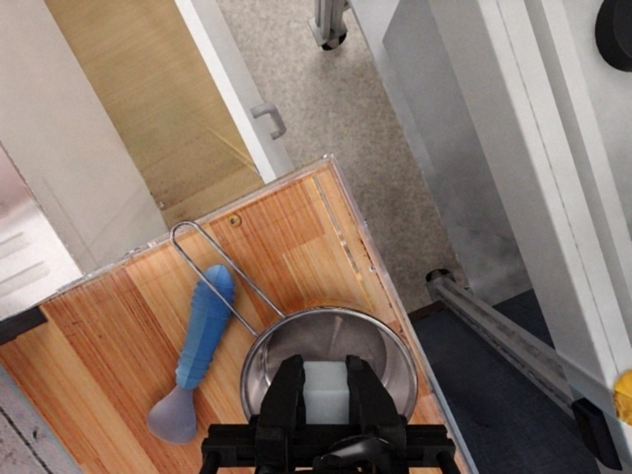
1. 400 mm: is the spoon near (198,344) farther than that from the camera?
No.
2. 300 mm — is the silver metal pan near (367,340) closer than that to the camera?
Yes.
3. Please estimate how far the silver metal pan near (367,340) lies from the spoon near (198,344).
approx 106 mm
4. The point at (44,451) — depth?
About 179 mm.
